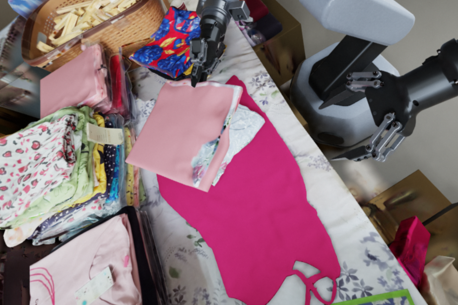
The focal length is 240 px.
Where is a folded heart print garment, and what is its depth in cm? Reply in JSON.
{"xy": [31, 164], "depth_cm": 59.4}
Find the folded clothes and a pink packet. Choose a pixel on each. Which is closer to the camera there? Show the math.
Folded clothes: pixel (60, 193), depth ≈ 55.3 cm
Pink packet: pixel (182, 148), depth ≈ 48.4 cm
Comparison: 48.4 < 55.3
Answer: pink packet
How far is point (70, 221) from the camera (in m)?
0.62
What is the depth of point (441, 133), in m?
1.23
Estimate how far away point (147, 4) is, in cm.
80.6
